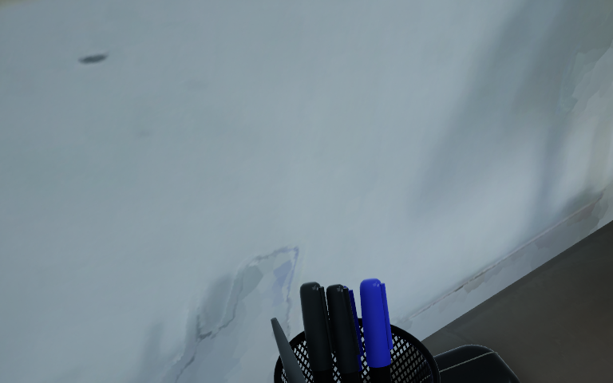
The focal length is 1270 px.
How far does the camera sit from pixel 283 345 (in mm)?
669

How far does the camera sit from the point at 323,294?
0.684 m

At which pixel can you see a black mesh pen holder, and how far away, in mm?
(421, 345), 691 mm

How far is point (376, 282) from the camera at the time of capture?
0.688 m

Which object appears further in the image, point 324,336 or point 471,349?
point 471,349

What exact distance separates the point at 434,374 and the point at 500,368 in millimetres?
116

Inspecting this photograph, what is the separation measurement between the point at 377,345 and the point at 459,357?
110mm

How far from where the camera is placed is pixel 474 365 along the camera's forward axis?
0.780m

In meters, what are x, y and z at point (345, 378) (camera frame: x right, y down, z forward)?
(0.021, 0.101, 0.690)

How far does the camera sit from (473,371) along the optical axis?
0.776m

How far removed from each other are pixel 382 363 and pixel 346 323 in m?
0.031

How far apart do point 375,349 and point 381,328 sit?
1.2 cm

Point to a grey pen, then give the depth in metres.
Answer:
(289, 355), 0.671 metres

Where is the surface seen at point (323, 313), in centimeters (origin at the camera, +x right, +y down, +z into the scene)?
(0.9, 6.6, 68.7)

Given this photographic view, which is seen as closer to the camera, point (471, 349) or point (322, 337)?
point (322, 337)

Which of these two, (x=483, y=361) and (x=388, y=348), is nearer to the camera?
(x=388, y=348)

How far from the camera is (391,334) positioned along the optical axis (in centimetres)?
69.5

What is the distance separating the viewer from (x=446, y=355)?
787 mm

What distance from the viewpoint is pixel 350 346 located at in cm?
68.7
